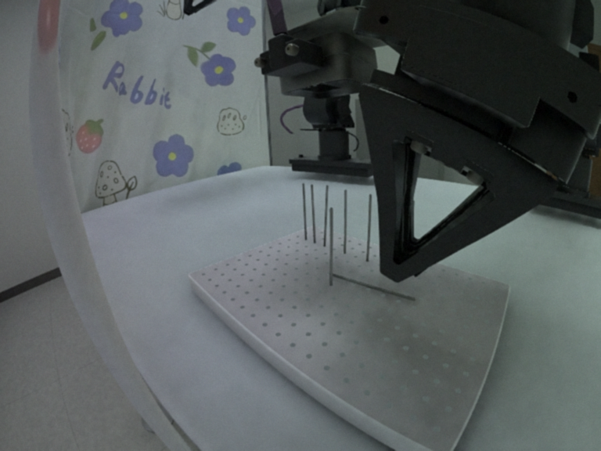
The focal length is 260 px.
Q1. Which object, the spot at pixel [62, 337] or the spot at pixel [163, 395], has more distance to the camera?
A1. The spot at pixel [62, 337].

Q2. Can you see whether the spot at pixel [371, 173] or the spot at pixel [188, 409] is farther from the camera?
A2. The spot at pixel [371, 173].

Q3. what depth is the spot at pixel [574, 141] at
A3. Approximately 3.4 cm.

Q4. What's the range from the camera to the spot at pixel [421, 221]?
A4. Approximately 27.7 cm.

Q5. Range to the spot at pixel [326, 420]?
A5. Approximately 8.1 cm.

